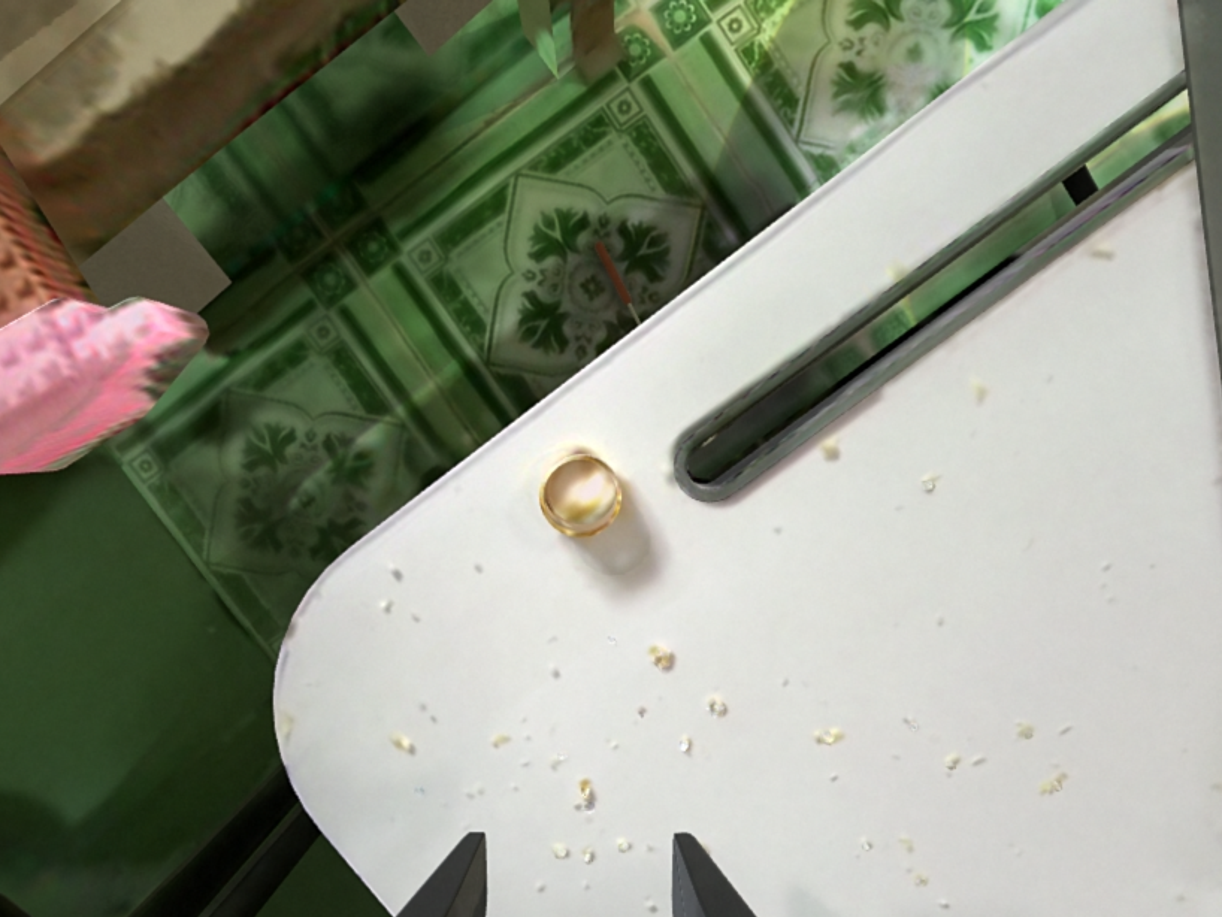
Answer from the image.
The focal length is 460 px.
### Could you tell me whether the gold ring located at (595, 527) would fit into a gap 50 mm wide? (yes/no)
yes

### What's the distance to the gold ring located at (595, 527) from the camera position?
127 mm

